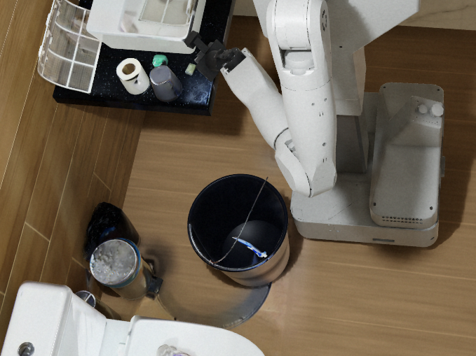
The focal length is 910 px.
width across the grey container seen at [168, 84] - 8 centimeters.
the bucket - width - 33 centimeters.
Euclidean distance the white mesh filter seen at [179, 1] to the mesh filter seen at [76, 59] - 36 centimeters.
the white mesh filter seen at [179, 1] distance to camera - 282 centimeters.
length (the grey container seen at [168, 84]) - 12 centimeters.
